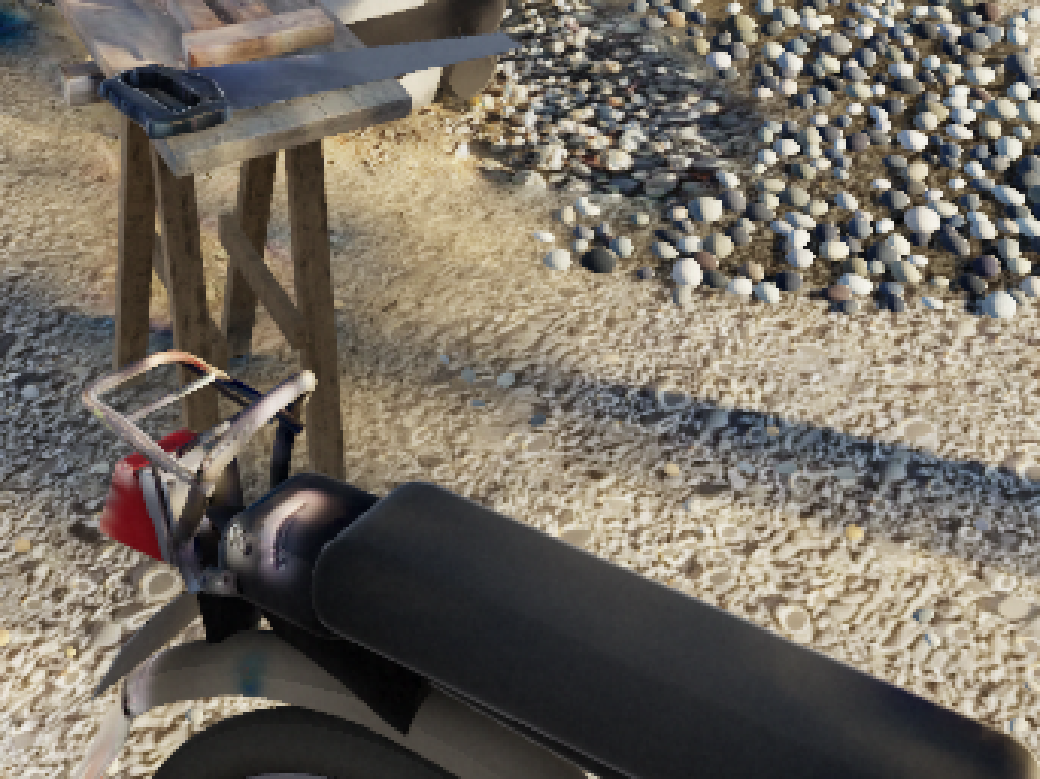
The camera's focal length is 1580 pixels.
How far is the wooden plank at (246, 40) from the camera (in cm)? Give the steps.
Actual size ≈ 19.8 cm
Opposite edges: (182, 53), (332, 23)
Apparent size = sqrt((332 - 182)^2 + (53 - 23)^2) = 153 px
Depth = focal length * actual size / apparent size = 1580 * 19.8 / 153 = 204.5 cm
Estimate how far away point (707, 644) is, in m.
1.356
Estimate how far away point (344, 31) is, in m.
2.059
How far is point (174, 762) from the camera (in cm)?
163.4
